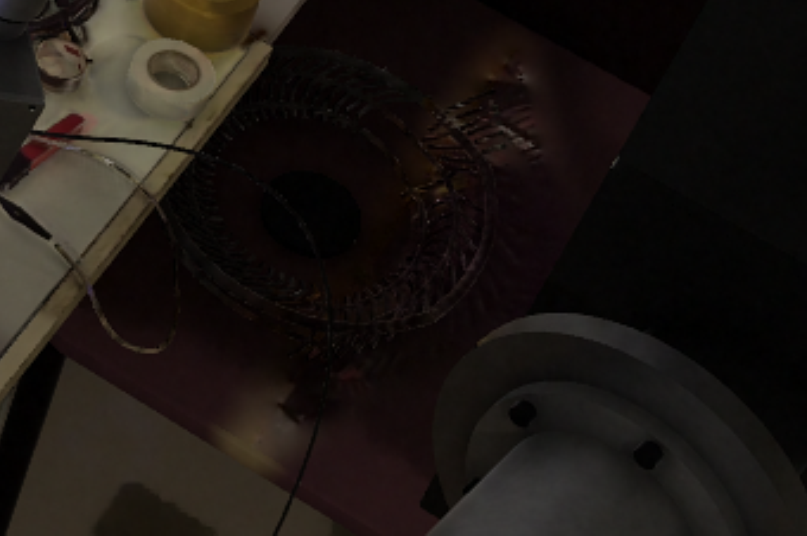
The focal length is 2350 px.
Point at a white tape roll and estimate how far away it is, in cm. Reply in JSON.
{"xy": [162, 107], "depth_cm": 177.0}
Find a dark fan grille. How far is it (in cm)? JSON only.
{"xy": [397, 84], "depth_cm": 215.4}
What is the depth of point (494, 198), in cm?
208.0
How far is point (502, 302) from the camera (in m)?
2.07
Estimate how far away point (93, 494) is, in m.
2.41
